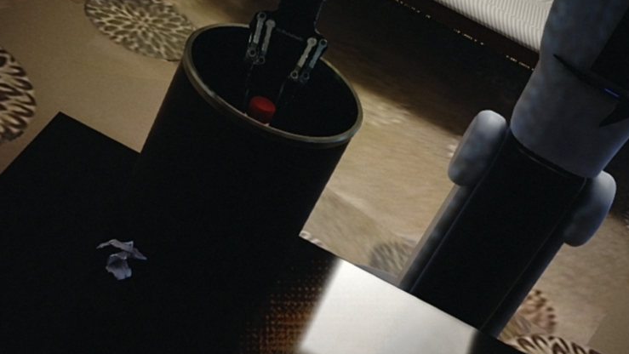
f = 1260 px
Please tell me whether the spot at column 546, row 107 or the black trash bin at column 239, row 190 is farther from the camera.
spot at column 546, row 107
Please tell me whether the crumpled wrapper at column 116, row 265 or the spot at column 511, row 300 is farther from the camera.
spot at column 511, row 300
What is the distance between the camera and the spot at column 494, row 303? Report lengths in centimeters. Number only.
228
